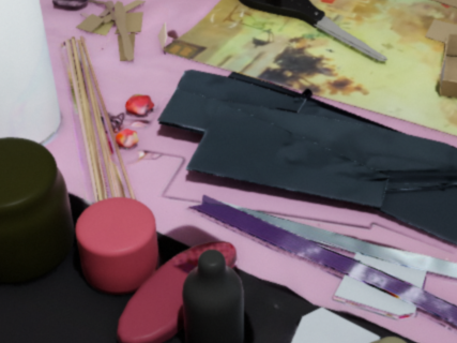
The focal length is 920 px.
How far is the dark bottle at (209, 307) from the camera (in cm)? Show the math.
Physical size: about 4.0 cm
Edge pixels: (183, 307), (244, 307)
Apparent size = 244 - 183 = 61 px
Distance = focal length * physical size / apparent size = 920 * 4.0 / 61 = 60.3 cm
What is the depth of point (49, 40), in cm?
93.7
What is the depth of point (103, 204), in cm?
68.4
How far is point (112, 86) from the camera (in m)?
0.878
